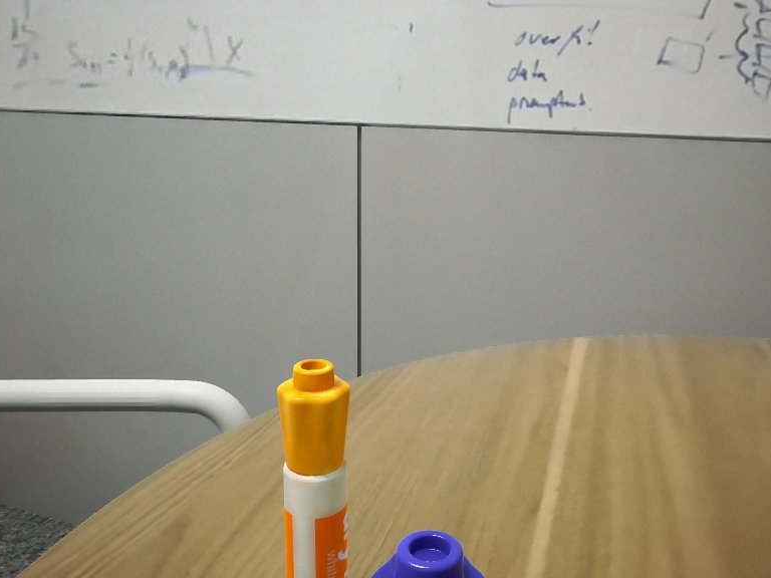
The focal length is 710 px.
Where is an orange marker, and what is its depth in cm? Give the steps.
Location: (319, 557)
Endpoints: (284, 518), (347, 518)
Apparent size = 347 − 284 = 63 px
Real size ≈ 1.7 cm
Depth = focal length × real size / apparent size = 710 × 1.7 / 63 = 19.2 cm
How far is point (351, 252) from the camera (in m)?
1.179
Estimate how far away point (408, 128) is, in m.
1.095
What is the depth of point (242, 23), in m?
1.148
